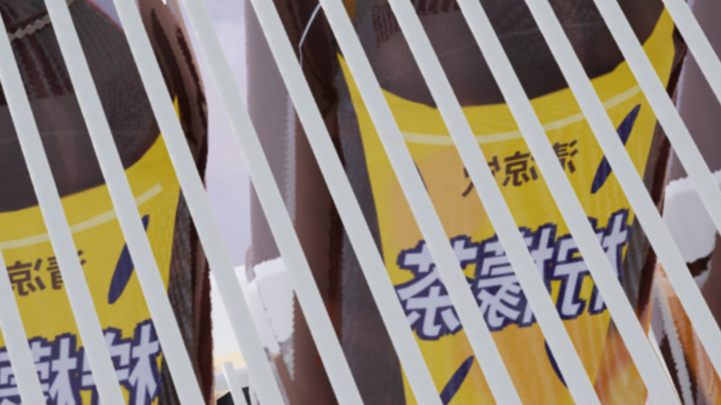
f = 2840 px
> Find the distance between the white fridge shelf at (x=627, y=182) and the camera. (Unit: centimetres) A rough figure will do. Just the number.
38
> I'd like the distance from the camera to the spot at pixel (x=172, y=248). (Unit: centimetres) A rough figure will do. Just the number.
54
> What's the length of the vector from the spot at pixel (x=585, y=345) to the spot at pixel (x=563, y=177), in centimetres? A rough figure will do. Just the number.
22
> Give the 3D distance separating the white fridge shelf at (x=627, y=182) and the spot at pixel (x=90, y=221). (Unit: centimetres) A rough figure will do. Just the number.
17
> Where along the depth axis is the spot at pixel (x=585, y=345), counting from the camera, in centimetres? A rough figure will do. Just the number.
60
> distance from camera to the spot at pixel (x=690, y=103), in centimetres? A rough figure will do. Just the number.
63
> As seen in the photo, which lies farther from the camera: the spot at pixel (x=563, y=177) or the spot at pixel (x=657, y=13)?
spot at pixel (x=657, y=13)
> depth from camera for the spot at pixel (x=401, y=204)
(Unit: centimetres) A rough figure will do. Just the number.
55
